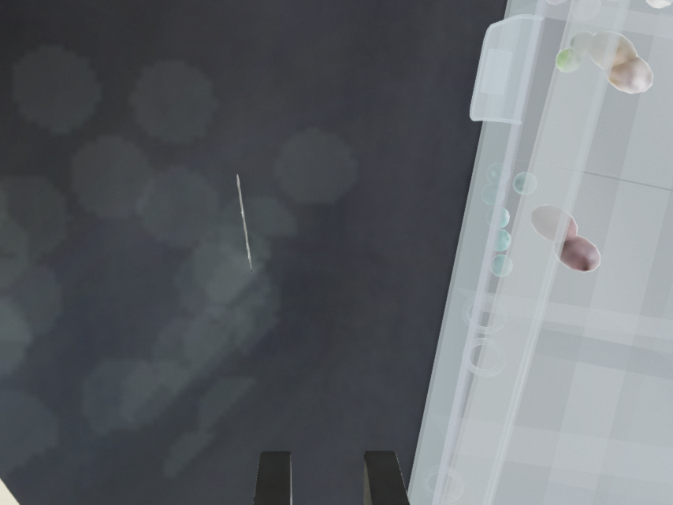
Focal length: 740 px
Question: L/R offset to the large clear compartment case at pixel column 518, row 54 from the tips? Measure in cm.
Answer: 5.9 to the right

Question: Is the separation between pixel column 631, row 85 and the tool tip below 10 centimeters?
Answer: No

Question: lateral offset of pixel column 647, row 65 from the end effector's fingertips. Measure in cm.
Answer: 9.2 to the right

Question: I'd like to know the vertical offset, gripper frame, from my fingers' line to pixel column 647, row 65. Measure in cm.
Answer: 8.8 up

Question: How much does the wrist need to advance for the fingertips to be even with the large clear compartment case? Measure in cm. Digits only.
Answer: 8.4

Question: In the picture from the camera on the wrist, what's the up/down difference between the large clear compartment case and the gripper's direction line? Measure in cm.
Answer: 8.9 up

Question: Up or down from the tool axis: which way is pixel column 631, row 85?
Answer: up

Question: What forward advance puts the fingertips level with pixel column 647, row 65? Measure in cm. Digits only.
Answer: 7.3

